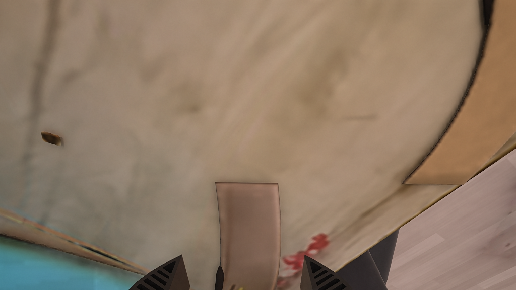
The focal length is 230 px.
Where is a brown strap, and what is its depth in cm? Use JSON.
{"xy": [245, 225], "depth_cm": 14.5}
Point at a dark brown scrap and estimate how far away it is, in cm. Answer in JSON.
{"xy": [54, 140], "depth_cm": 11.7}
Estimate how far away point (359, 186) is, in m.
0.13
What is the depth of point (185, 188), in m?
0.13
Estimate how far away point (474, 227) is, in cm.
88.8
